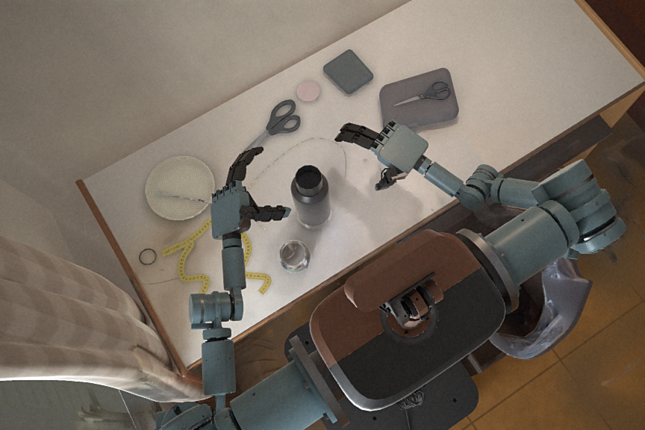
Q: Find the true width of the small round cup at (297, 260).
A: 0.08m
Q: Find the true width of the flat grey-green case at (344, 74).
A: 0.12m
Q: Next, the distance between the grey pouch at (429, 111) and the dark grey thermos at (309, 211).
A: 0.47m
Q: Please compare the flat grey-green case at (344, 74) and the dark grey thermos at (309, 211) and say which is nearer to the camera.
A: The dark grey thermos
